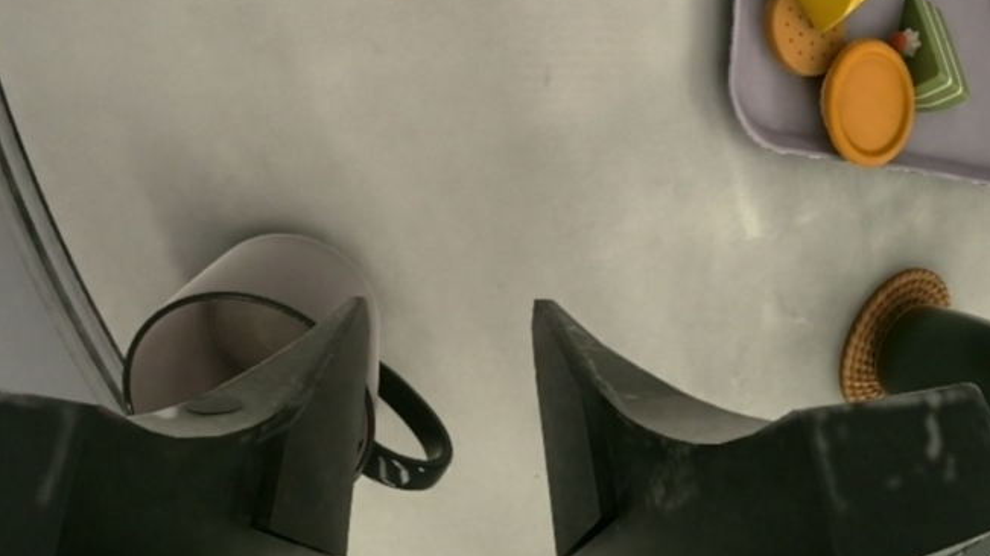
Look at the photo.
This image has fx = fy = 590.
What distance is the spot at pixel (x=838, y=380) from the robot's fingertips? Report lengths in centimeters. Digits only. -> 29.3
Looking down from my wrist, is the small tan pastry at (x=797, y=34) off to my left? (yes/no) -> no
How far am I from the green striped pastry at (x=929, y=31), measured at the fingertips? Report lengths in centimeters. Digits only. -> 28.8
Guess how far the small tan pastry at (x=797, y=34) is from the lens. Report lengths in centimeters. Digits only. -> 23.6
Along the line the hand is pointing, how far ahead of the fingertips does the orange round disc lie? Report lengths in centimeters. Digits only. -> 11.2
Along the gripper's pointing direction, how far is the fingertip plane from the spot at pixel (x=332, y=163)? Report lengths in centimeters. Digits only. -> 10.3
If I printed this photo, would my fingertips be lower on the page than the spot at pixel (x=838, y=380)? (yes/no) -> no
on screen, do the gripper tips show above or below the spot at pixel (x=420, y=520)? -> above
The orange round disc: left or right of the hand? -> right
